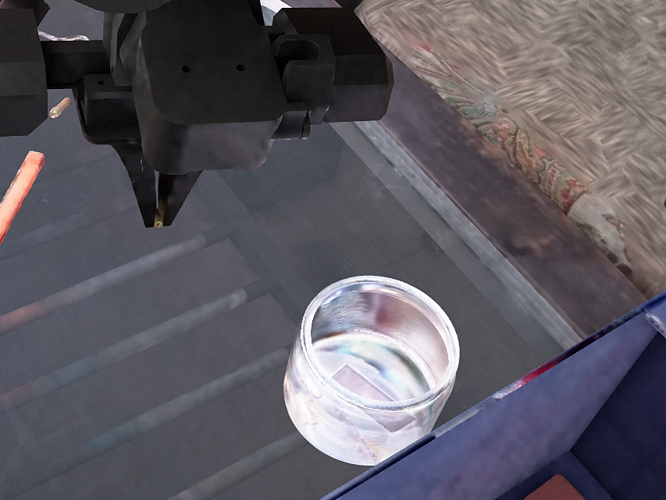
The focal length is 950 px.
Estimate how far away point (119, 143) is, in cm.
38.7
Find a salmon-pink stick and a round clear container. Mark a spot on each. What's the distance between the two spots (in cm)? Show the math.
Salmon-pink stick: pixel (12, 205), depth ≈ 49.9 cm
Round clear container: pixel (374, 394), depth ≈ 45.6 cm
Gap in the image plane ≈ 20.8 cm
Depth gap = 49.9 - 45.6 = 4.3 cm
Distance = √(gap in the image plane² + depth gap²) = √(20.8² + 4.3²) = 21.2 cm
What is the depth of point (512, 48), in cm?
78.5
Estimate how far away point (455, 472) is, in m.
0.342
